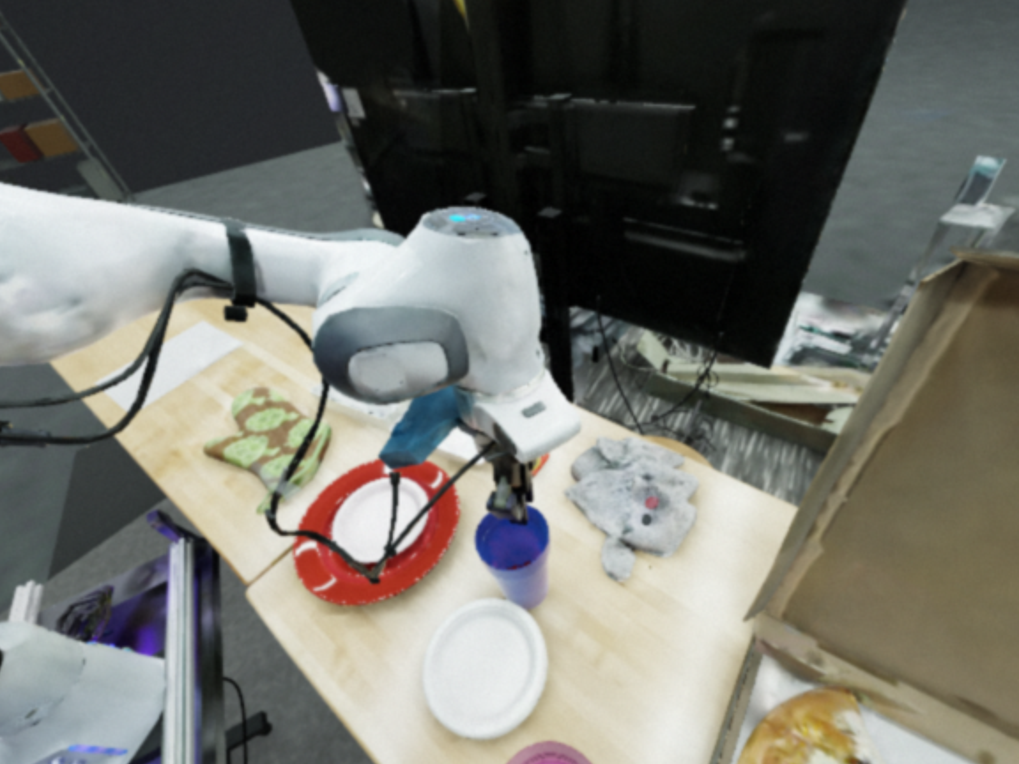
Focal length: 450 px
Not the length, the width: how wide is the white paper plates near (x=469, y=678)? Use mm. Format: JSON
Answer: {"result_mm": 153}
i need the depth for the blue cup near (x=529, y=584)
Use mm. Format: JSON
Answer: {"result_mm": 540}
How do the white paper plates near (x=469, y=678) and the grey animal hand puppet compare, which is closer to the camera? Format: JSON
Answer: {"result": "white paper plates"}
